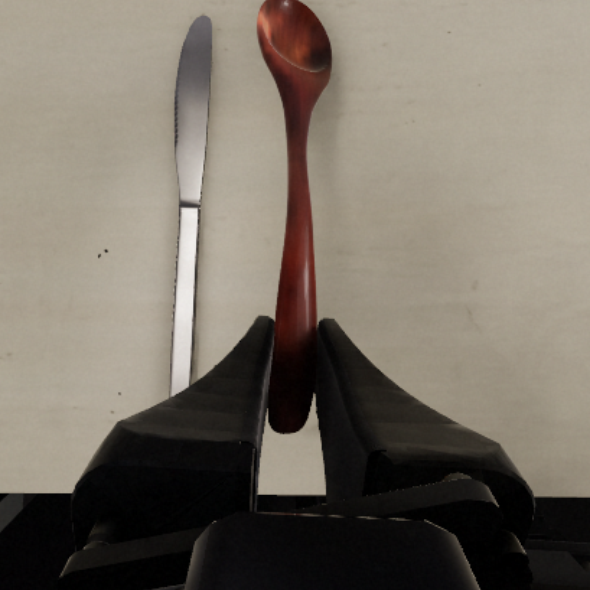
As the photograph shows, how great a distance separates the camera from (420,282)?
19.8 centimetres

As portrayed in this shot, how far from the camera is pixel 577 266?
20.0 cm

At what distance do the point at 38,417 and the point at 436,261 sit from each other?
233 millimetres

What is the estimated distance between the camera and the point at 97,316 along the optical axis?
0.641ft

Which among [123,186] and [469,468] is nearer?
[469,468]

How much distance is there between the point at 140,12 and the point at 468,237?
0.716ft

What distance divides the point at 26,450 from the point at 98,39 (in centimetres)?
22.8

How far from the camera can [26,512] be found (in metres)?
0.591

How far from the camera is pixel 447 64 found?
0.178m

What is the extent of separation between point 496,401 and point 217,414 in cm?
19.4

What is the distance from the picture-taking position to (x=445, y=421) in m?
0.069

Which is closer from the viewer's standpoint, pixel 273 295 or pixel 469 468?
pixel 469 468

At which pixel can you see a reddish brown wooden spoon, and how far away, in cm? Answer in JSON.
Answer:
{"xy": [295, 365], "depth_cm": 11.1}

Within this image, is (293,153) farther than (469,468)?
Yes

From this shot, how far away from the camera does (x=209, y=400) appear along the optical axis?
0.071 m

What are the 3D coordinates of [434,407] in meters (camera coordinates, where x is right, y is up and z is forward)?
(0.075, -0.054, 0.211)

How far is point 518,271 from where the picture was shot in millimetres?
199

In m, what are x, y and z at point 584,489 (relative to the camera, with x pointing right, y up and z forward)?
(0.156, -0.097, 0.222)

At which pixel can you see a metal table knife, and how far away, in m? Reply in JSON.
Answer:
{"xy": [189, 176], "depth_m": 0.181}
